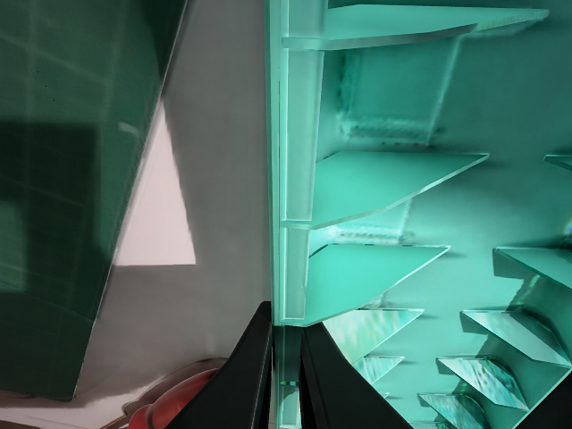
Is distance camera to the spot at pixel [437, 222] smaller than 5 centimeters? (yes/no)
No
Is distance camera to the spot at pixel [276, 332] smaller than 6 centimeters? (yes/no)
No
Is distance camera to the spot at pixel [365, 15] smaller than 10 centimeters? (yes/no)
Yes
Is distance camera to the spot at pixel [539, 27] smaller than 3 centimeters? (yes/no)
No
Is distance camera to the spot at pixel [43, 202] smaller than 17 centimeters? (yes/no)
Yes
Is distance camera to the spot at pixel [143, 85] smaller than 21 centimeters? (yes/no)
Yes
